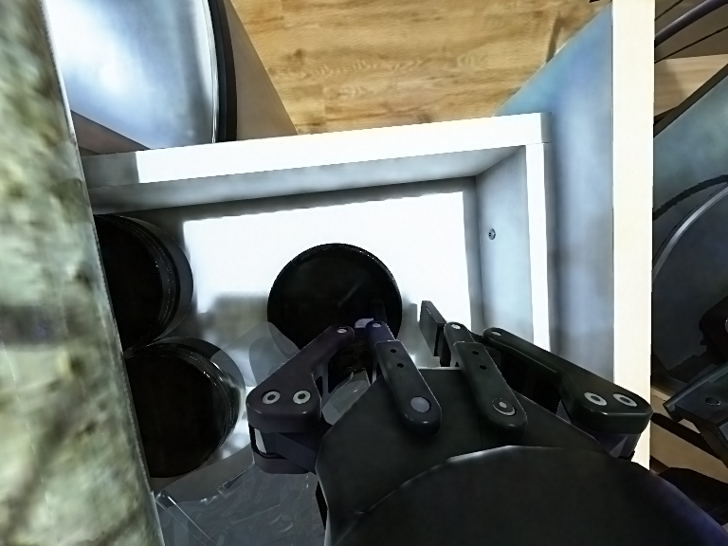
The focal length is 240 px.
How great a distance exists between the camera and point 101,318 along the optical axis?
8.4cm

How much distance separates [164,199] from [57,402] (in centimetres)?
12.9

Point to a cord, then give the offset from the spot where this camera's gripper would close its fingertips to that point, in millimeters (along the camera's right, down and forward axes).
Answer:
(692, 217), offset (188, -65, -18)

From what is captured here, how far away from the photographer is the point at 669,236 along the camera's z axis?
0.16 meters

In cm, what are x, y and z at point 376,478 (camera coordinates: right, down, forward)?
(0.3, 4.9, 5.6)

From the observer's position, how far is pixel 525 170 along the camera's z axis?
0.13 meters

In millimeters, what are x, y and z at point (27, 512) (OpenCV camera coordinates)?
(-93, 66, 65)

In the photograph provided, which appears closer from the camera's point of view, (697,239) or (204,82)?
(697,239)

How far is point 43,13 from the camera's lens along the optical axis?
0.08 metres

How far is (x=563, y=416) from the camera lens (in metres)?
0.09

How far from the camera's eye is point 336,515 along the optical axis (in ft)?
0.17

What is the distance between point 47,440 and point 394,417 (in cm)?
10.0

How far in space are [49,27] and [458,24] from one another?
1.19 m

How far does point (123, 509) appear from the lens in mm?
83

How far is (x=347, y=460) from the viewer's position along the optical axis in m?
0.06

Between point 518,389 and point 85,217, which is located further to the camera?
point 518,389

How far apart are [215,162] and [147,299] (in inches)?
5.00
